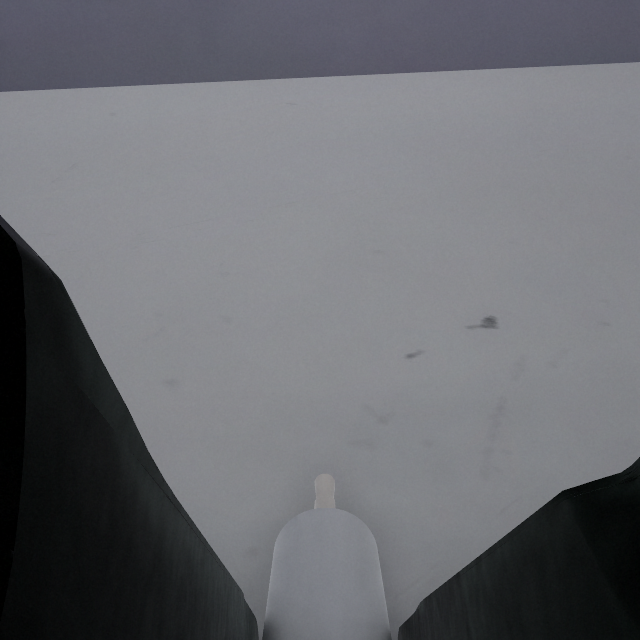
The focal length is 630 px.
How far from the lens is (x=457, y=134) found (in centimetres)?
33.5

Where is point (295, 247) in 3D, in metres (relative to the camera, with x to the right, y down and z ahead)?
(-0.009, -0.027, 0.236)

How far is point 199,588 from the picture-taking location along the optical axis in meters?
0.040

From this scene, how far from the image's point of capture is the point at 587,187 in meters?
0.278

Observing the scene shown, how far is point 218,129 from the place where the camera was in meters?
0.343

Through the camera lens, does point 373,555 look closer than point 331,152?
Yes

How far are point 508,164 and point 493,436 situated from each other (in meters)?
0.182

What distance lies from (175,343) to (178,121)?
0.207m

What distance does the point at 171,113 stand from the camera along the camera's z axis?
1.201 ft

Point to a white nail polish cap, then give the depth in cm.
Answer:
[321,602], 7.1 cm

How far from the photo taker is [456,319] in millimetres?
198

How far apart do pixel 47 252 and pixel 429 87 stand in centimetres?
27.3

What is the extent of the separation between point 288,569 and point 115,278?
160 mm

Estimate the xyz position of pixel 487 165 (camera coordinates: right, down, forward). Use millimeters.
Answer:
(79, -73, 300)

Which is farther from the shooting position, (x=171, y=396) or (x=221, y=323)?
(x=221, y=323)

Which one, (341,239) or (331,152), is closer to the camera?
(341,239)

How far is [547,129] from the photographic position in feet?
1.116

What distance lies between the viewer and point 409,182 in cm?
28.4
